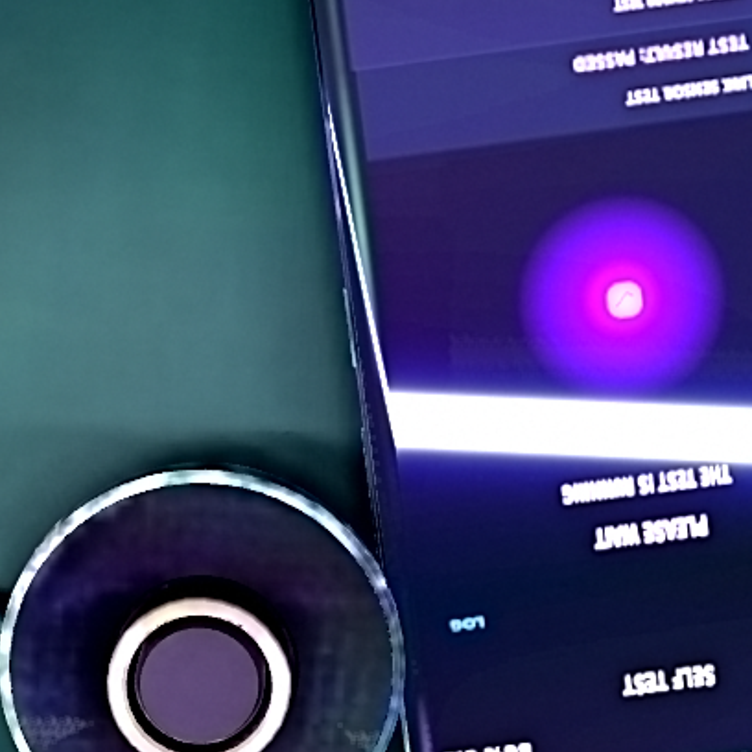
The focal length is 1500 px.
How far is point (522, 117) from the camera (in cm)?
20.0
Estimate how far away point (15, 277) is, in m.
0.212
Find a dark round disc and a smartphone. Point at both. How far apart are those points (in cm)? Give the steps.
Dark round disc: at (240, 749), depth: about 19.7 cm
Smartphone: at (574, 609), depth: about 20.7 cm
Offset in the image plane: about 4.9 cm
Depth offset = 20.7 - 19.7 = 1.0 cm
Straight-line distance = sqrt(offset in the image plane^2 + depth offset^2) = sqrt(4.9^2 + 1.0^2) = 5.0 cm
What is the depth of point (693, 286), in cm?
20.2
